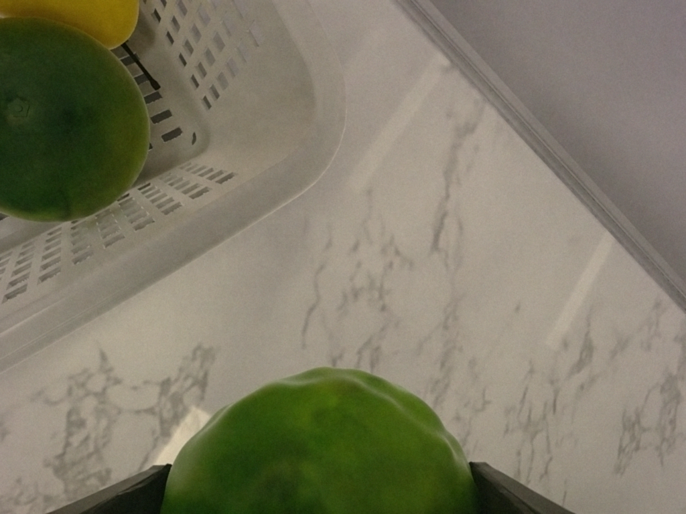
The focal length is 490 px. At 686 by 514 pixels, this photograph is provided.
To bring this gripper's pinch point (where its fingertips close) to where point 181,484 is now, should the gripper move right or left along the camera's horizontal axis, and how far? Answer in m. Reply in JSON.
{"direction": "left", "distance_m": 0.027}

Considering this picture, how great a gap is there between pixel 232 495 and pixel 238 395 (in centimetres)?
17.2

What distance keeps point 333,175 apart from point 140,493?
7.88 inches

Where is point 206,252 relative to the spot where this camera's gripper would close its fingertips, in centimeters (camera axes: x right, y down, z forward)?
(-3.6, -5.1, 3.0)

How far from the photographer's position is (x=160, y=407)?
24.2cm

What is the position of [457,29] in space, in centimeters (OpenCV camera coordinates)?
(7.4, -14.7, 31.5)

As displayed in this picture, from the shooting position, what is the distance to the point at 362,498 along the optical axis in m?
0.090

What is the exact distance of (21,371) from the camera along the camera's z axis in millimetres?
220

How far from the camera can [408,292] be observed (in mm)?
294

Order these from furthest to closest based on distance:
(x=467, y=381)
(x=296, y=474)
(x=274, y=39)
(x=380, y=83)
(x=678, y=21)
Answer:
(x=467, y=381) > (x=380, y=83) > (x=678, y=21) > (x=274, y=39) > (x=296, y=474)

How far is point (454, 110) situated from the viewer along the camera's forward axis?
305 mm

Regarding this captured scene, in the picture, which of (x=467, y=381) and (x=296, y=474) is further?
(x=467, y=381)

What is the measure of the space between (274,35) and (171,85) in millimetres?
96

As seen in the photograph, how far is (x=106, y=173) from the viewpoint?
17.8cm

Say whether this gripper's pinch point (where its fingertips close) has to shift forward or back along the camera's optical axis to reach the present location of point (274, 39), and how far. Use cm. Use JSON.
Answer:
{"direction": "forward", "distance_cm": 4.3}

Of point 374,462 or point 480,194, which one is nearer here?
point 374,462

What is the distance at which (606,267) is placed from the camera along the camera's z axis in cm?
35.6

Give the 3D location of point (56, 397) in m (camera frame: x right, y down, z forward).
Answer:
(-0.132, 0.065, 0.225)

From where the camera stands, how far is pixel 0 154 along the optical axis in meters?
0.159

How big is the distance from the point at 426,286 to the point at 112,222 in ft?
0.600

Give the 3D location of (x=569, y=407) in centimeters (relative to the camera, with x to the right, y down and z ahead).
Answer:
(15.9, 10.7, 34.4)

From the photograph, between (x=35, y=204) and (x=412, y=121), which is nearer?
(x=35, y=204)

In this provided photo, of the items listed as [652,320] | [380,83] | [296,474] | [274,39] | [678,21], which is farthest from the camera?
[652,320]

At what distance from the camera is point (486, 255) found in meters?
0.315

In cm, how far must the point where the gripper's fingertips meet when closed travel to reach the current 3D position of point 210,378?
14.6

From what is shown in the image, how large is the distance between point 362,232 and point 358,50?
0.104 m

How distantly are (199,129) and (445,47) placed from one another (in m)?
0.178
